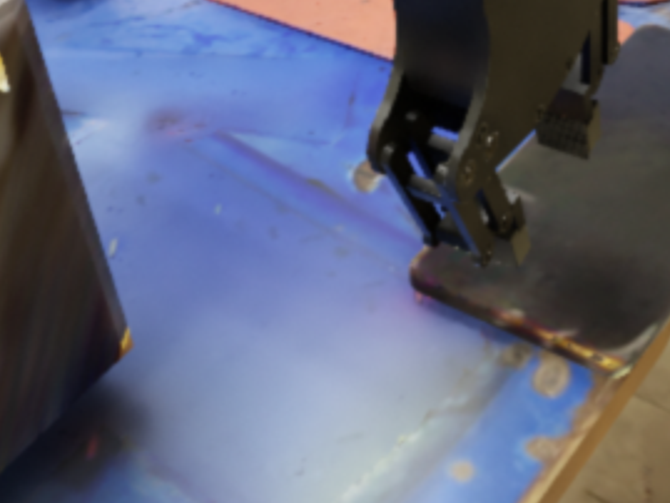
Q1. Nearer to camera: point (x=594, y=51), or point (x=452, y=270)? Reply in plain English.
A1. Point (x=594, y=51), I think.

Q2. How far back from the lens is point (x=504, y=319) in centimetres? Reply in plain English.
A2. I'd say 36.5 cm.

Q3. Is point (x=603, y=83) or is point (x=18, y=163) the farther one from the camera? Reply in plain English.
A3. Point (x=603, y=83), I'd say.

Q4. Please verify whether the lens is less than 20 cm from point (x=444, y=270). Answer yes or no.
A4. no

